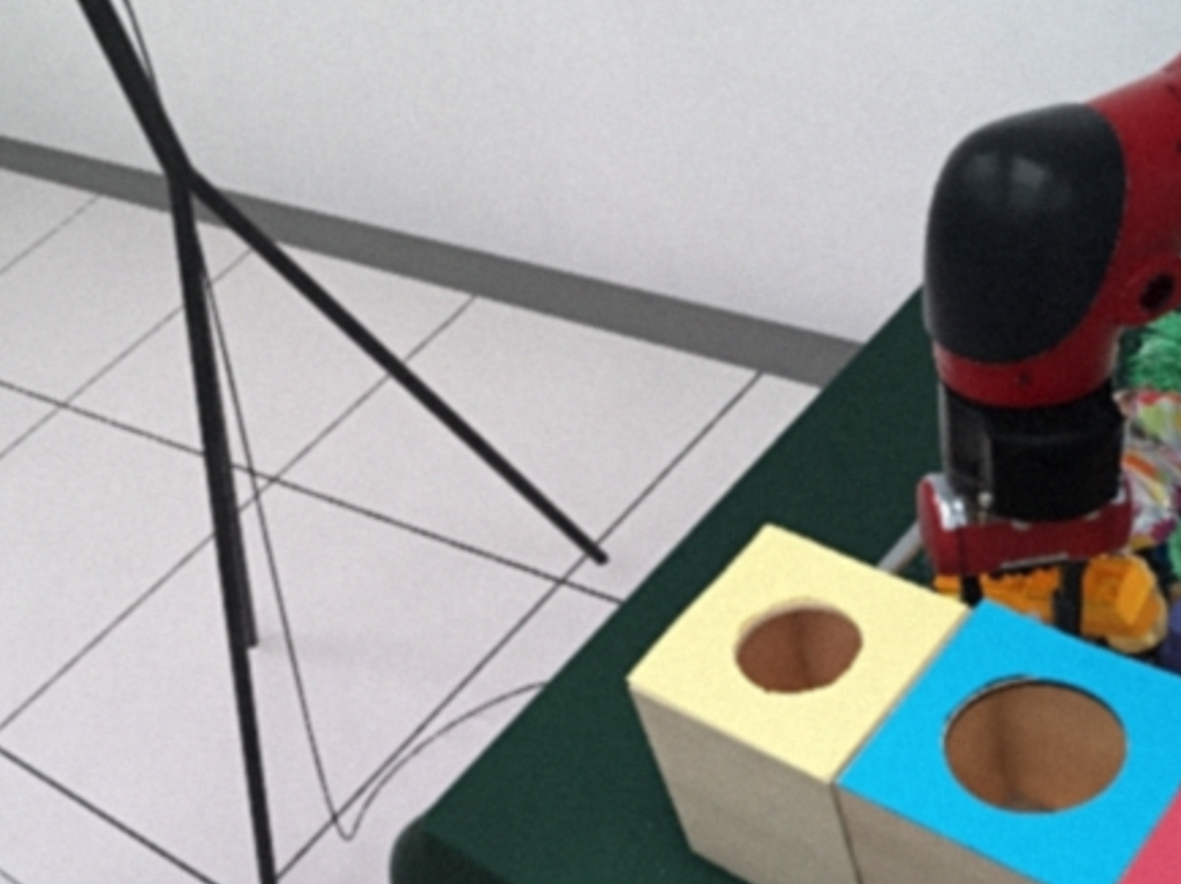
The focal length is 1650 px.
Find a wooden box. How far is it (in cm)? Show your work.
Pixel: (812, 624)
Edges: (729, 873), (857, 563)
Size in pixels = sqrt((857 - 729)^2 + (873 - 563)^2) = 335 px
Actual size: about 19.5 cm
Distance = focal length * actual size / size in pixels = 1650 * 19.5 / 335 = 96.0 cm
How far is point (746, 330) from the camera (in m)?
2.417
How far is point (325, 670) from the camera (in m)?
2.297
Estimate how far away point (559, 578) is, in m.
2.274
